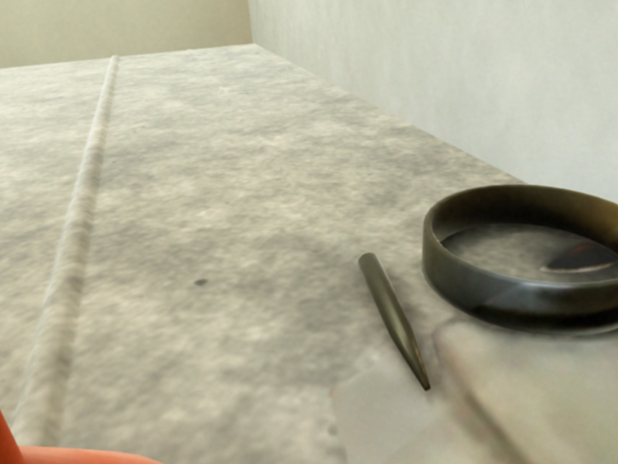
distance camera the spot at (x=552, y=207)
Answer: The camera is 331 mm from the spot at (x=552, y=207).
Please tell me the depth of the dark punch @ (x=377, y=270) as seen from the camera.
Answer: I'd say 282 mm.
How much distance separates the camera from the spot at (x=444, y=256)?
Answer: Roughly 263 mm.
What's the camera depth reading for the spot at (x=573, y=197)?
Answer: The depth is 319 mm.
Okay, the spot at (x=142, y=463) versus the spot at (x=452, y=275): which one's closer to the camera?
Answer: The spot at (x=142, y=463) is closer.
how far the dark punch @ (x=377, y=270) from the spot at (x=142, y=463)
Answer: My estimate is 179 mm.
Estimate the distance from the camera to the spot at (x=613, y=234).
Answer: Around 302 mm.
